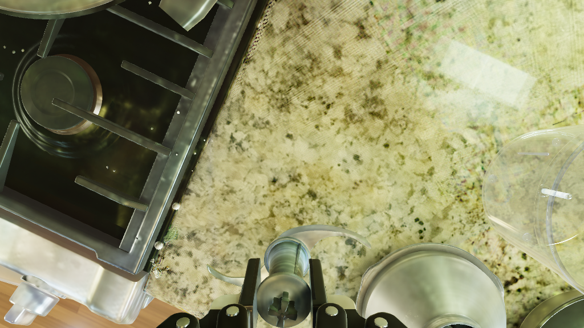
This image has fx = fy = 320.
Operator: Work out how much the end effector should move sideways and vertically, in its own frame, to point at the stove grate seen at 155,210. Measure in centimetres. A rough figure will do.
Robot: Move 13 centimetres to the left and 2 centimetres down.
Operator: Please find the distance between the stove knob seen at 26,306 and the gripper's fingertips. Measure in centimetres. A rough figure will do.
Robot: 31 centimetres away.
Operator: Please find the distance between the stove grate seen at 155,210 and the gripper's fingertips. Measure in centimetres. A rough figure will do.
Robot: 19 centimetres away.
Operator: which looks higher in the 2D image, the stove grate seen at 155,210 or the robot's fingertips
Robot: In the 2D image, the stove grate seen at 155,210 appears higher than the robot's fingertips.
